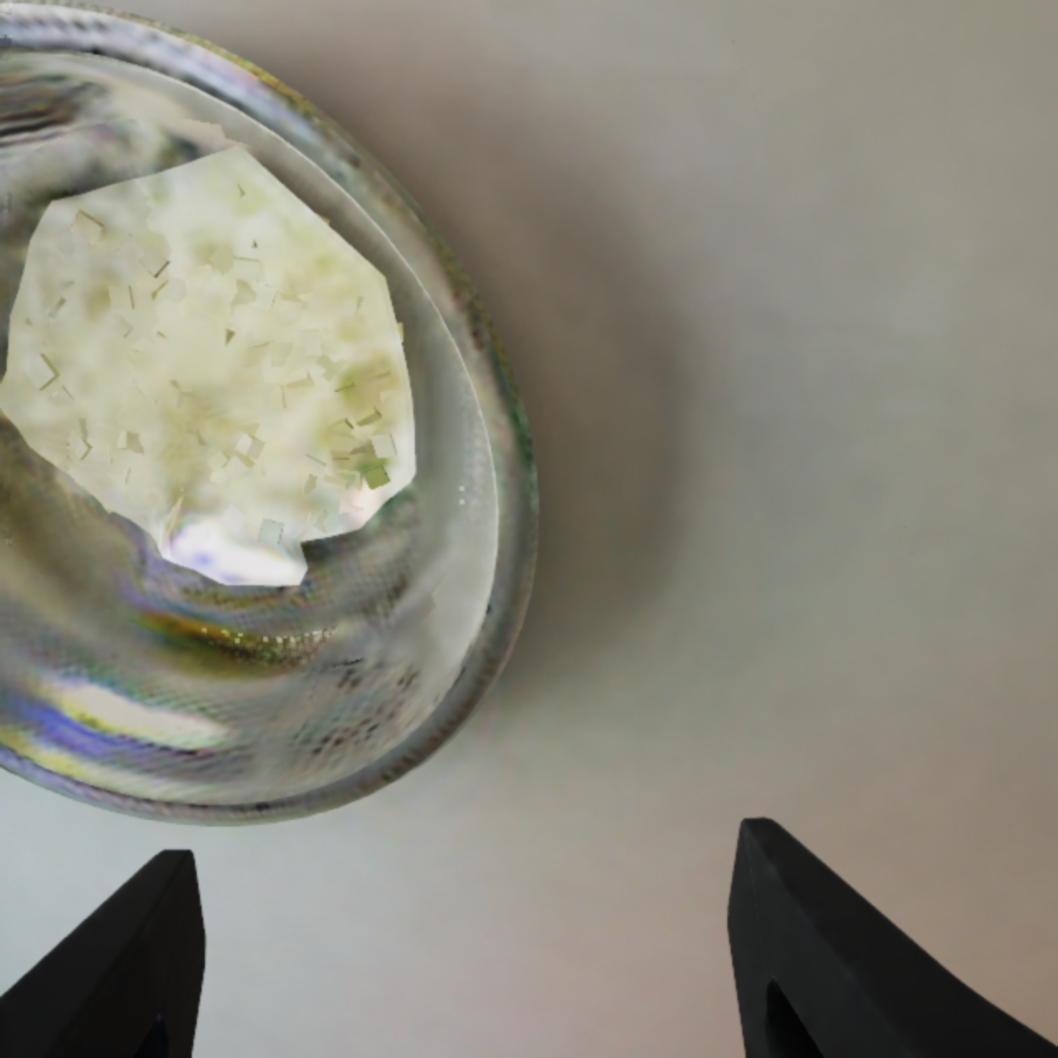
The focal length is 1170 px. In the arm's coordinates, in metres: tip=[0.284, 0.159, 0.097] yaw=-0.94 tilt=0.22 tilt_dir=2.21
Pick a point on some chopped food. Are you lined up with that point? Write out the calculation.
Chopped food: at (228, 389)
Going straight down, the gripper lands at: (598, 448)
Offset right in the picture ≈ -0.063 m
Offset up in the picture ≈ 0.010 m
Picture right, in the arm's axes = (cos(yaw), sin(yaw)) = (cos(-0.94), sin(-0.94)) = (0.590, -0.808)
Picture up, in the arm's axes = (-sin(yaw), cos(yaw)) = (0.808, 0.590)
Move = offset right · picture right + offset up · picture up = -0.063 · (0.590, -0.808) + 0.010 · (0.808, 0.590) = (-0.029, 0.057) m
Target = tip + move = (0.284, 0.159) + (-0.029, 0.057) = (0.255, 0.216) m
Distance to move = √((-0.029)² + 0.057²) = 0.064 m
Lined up (within 0.02 m)? 0.064 ≥ 0.02, so no
